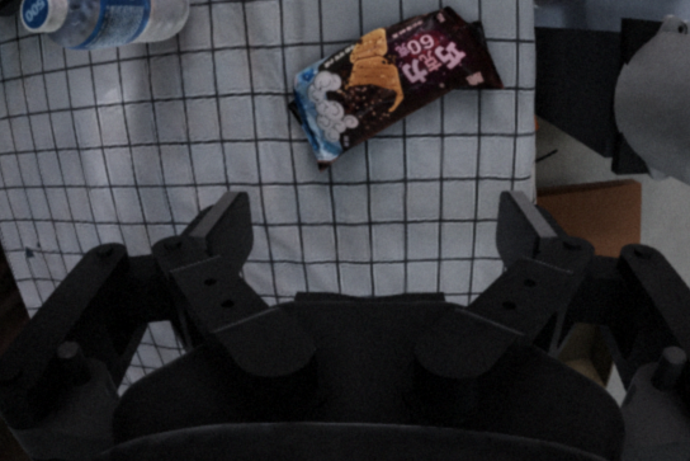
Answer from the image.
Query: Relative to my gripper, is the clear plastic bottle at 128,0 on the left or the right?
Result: left
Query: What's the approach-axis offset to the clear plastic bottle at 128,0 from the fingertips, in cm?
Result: 15.8 cm
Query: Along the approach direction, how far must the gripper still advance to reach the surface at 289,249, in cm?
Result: 28.6 cm
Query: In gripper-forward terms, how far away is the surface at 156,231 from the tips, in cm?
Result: 28.4 cm
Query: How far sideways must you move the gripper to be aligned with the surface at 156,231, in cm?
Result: left by 26.0 cm
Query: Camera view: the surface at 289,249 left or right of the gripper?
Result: left
